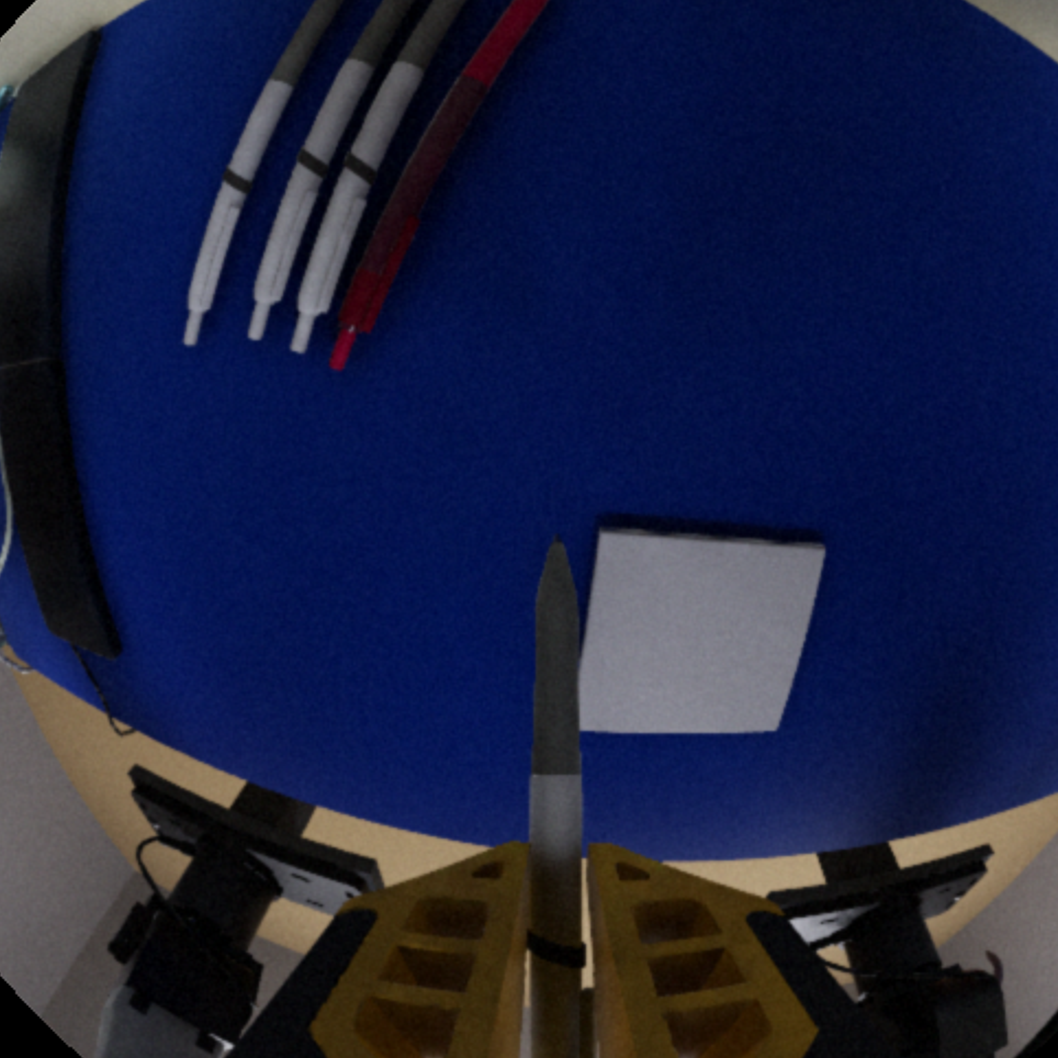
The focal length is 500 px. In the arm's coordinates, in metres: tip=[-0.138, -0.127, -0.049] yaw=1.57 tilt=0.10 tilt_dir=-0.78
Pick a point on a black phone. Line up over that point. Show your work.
Black phone: at (47, 424)
Going straight down, the gripper lands at: (558, 844)
Error right in the image ≈ -0.246 m
Error up in the image ≈ 0.078 m
Image right, in the arm's axes = (cos(yaw), sin(yaw)) = (cos(1.57), sin(1.57)) = (0.001, 1.000)
Image up, in the arm's axes = (-sin(yaw), cos(yaw)) = (-1.000, 0.001)
Move = error right × image right + error up × image up = -0.246 × (0.001, 1.000) + 0.078 × (-1.000, 0.001) = (-0.078, -0.246) m
Target = tip + move = (-0.138, -0.127) + (-0.078, -0.246) = (-0.216, -0.373) m
Length of the move = √((-0.078)² + (-0.246)²) = 0.258 m
Lined up before moving (within 0.02 m)? 0.258 ≥ 0.02, so no
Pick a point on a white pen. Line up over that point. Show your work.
White pen: at (358, 159)
Going straight down, the gripper lands at: (558, 844)
Error right in the image ≈ -0.062 m
Error up in the image ≈ 0.147 m
Image right, in the arm's axes = (cos(yaw), sin(yaw)) = (cos(1.57), sin(1.57)) = (0.001, 1.000)
Image up, in the arm's axes = (-sin(yaw), cos(yaw)) = (-1.000, 0.001)
Move = error right × image right + error up × image up = -0.062 × (0.001, 1.000) + 0.147 × (-1.000, 0.001) = (-0.147, -0.062) m
Target = tip + move = (-0.138, -0.127) + (-0.147, -0.062) = (-0.285, -0.189) m
Length of the move = √((-0.147)² + (-0.062)²) = 0.160 m
Lined up before moving (within 0.02 m)? 0.160 ≥ 0.02, so no
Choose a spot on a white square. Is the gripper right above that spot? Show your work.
White square: at (729, 600)
Going straight down, the gripper lands at: (558, 844)
Error right in the image ≈ 0.051 m
Error up in the image ≈ 0.012 m
Image right, in the arm's axes = (cos(yaw), sin(yaw)) = (cos(1.57), sin(1.57)) = (0.001, 1.000)
Image up, in the arm's axes = (-sin(yaw), cos(yaw)) = (-1.000, 0.001)
Move = error right × image right + error up × image up = 0.051 × (0.001, 1.000) + 0.012 × (-1.000, 0.001) = (-0.012, 0.051) m
Target = tip + move = (-0.138, -0.127) + (-0.012, 0.051) = (-0.150, -0.076) m
Length of the move = √((-0.012)² + 0.051²) = 0.052 m
Lined up (within 0.02 m)? 0.052 ≥ 0.02, so no
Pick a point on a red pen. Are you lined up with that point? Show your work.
Red pen: at (409, 192)
Going straight down, the gripper lands at: (558, 844)
Error right in the image ≈ -0.046 m
Error up in the image ≈ 0.134 m
Image right, in the arm's axes = (cos(yaw), sin(yaw)) = (cos(1.57), sin(1.57)) = (0.001, 1.000)
Image up, in the arm's axes = (-sin(yaw), cos(yaw)) = (-1.000, 0.001)
Move = error right × image right + error up × image up = -0.046 × (0.001, 1.000) + 0.134 × (-1.000, 0.001) = (-0.134, -0.046) m
Target = tip + move = (-0.138, -0.127) + (-0.134, -0.046) = (-0.272, -0.173) m
Length of the move = √((-0.134)² + (-0.046)²) = 0.142 m
Lined up (within 0.02 m)? 0.142 ≥ 0.02, so no
